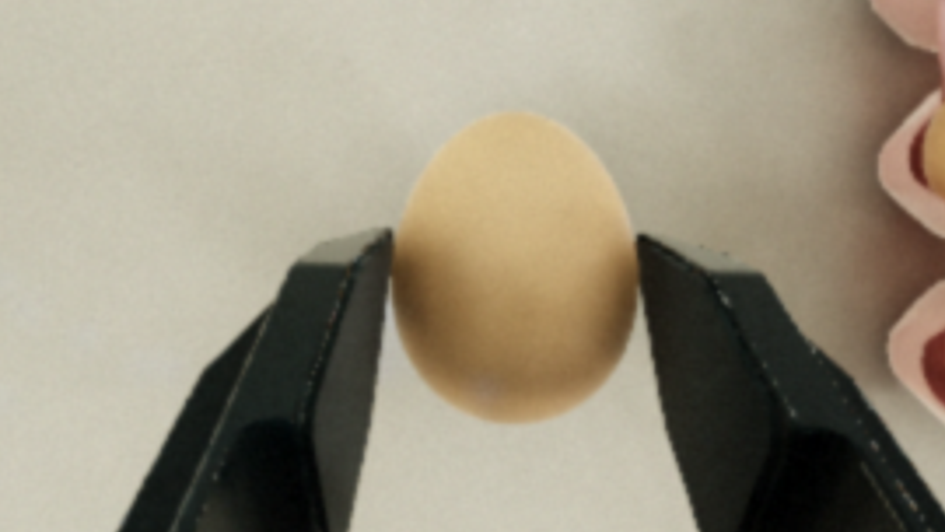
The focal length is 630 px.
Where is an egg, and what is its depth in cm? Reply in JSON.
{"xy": [544, 243], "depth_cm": 9.2}
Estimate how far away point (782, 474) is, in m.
0.062
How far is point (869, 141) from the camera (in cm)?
17.4
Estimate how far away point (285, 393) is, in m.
0.061
